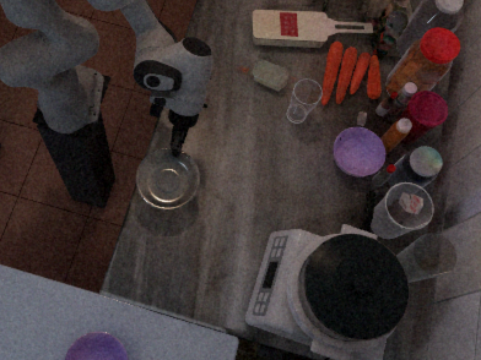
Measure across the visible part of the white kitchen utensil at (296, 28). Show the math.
Physical size ~ 36.7 cm
Edges: (252, 27), (373, 31)
Apparent size = sqrt((373 - 252)**2 + (31 - 27)**2) = 121 px
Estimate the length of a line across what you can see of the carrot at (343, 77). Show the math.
Physical size ~ 18.0 cm
Edges: (336, 102), (353, 47)
Apparent size = sqrt((353 - 336)**2 + (102 - 47)**2) = 58 px
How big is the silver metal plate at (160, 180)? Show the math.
Physical size ~ 16.7 cm
Edges: (136, 179), (200, 179)
Apparent size = 200 - 136 = 64 px
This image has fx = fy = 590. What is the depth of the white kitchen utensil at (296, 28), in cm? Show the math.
Depth = focal length * physical size / apparent size = 590 * 36.7 / 121 = 179.0 cm
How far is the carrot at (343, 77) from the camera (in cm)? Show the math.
Depth = focal length * physical size / apparent size = 590 * 18.0 / 58 = 183.1 cm
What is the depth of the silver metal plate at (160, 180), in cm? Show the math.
Depth = focal length * physical size / apparent size = 590 * 16.7 / 64 = 154.0 cm
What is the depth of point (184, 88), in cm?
135.4
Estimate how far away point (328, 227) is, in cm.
161.4
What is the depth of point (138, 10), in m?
1.329
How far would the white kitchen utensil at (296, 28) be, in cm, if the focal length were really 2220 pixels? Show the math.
Depth = focal length * physical size / apparent size = 2220 * 36.7 / 121 = 673.3 cm
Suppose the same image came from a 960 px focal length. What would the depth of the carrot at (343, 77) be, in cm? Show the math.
Depth = focal length * physical size / apparent size = 960 * 18.0 / 58 = 297.9 cm
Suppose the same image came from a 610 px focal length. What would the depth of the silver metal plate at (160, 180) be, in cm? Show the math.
Depth = focal length * physical size / apparent size = 610 * 16.7 / 64 = 159.2 cm
